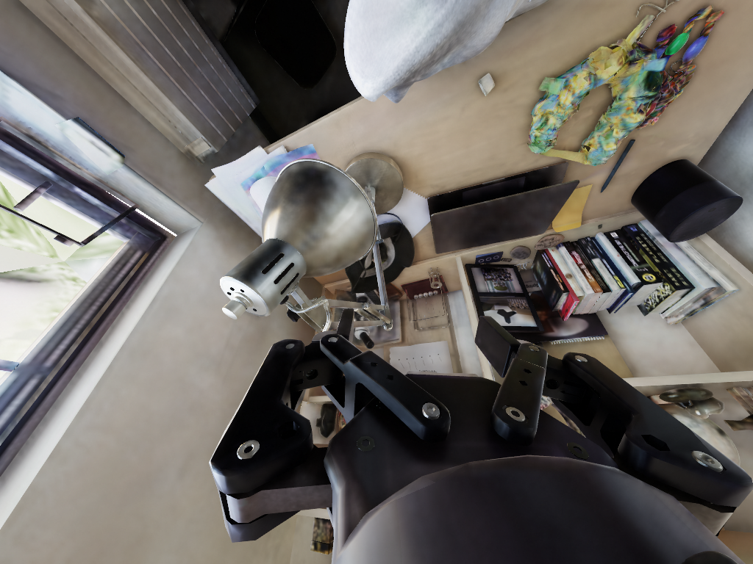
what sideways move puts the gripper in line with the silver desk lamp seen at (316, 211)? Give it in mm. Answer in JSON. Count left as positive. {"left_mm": 86}
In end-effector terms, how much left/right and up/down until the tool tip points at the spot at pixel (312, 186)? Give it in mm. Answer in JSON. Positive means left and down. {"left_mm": 92, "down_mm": -100}
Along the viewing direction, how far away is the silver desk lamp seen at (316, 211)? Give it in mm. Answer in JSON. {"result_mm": 232}
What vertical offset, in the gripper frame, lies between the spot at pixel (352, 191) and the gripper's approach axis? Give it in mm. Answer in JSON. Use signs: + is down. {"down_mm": -97}
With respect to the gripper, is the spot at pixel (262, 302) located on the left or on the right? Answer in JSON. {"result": "left"}
